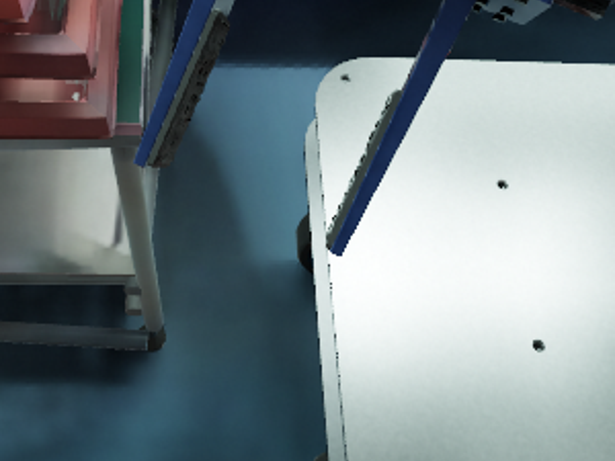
The distance between the lens and the spot at (58,269) is 926 mm.
The z-distance from the camera to the spot at (611,95) is 947 mm.
Between the spot at (222,74) and the spot at (247,291), the object deeper in the scene is the spot at (222,74).
The distance between the lens and the spot at (33,418) is 1026 mm.
In this image, the depth of the spot at (242,177) is roughly 1246 mm.
